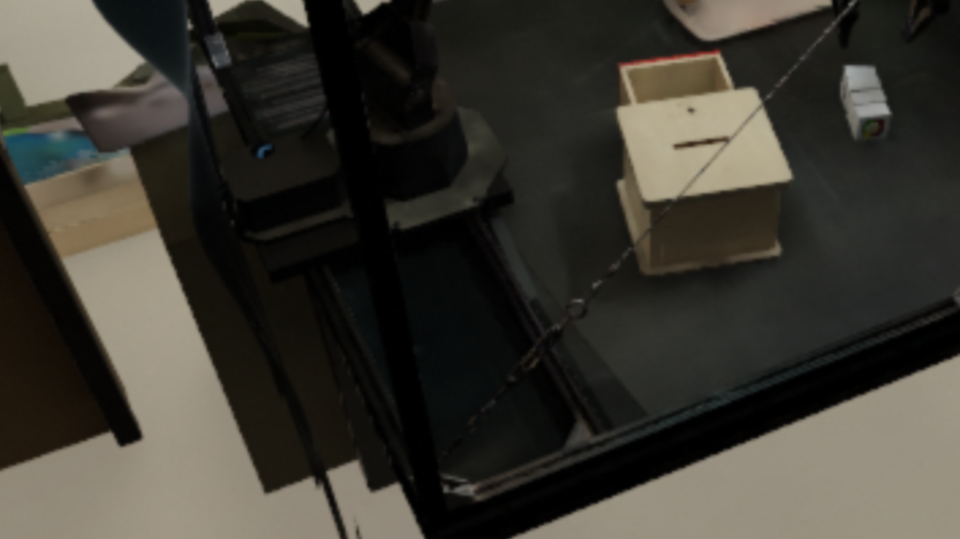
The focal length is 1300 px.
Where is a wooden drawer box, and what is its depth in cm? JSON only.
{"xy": [741, 219], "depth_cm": 132.6}
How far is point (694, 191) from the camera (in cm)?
127.9
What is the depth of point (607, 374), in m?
1.278
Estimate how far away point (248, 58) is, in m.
1.600
